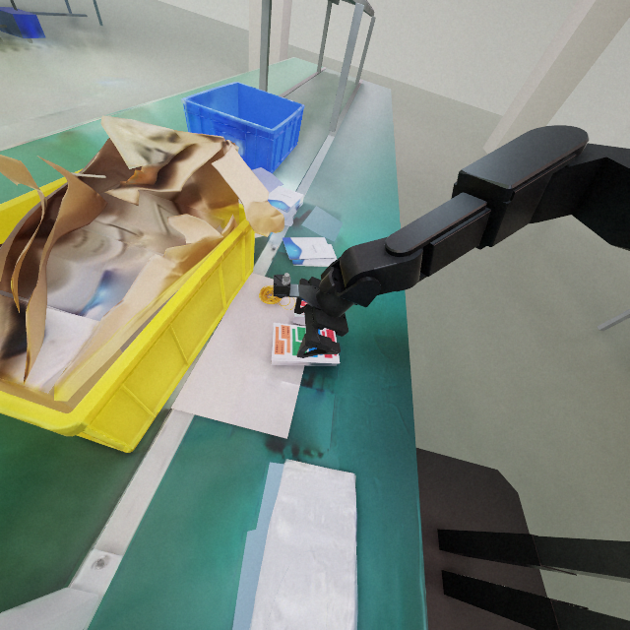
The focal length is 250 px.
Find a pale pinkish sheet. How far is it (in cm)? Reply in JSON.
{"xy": [241, 380], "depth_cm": 47.1}
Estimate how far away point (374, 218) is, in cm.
98.4
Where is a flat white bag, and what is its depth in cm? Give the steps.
Position in the image: (304, 591)
Endpoints: (266, 545), (351, 561)
Size in the image = sqrt((351 - 266)**2 + (561 - 545)**2) = 86 px
Physical size ~ 11.6 cm
Distance from the camera = focal length * physical size / size in the image = 250 * 11.6 / 86 = 33.7 cm
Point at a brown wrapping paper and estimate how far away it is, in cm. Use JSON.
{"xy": [220, 182], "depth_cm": 50.3}
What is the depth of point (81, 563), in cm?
30.0
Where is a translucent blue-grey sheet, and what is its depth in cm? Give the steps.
Position in the image: (318, 218)
Endpoints: (309, 215), (338, 232)
Size in the image = sqrt((338 - 309)**2 + (232 - 215)**2) = 34 px
Physical size ~ 12.2 cm
Distance from the camera = focal length * physical size / size in the image = 250 * 12.2 / 34 = 89.7 cm
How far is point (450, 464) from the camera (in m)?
0.94
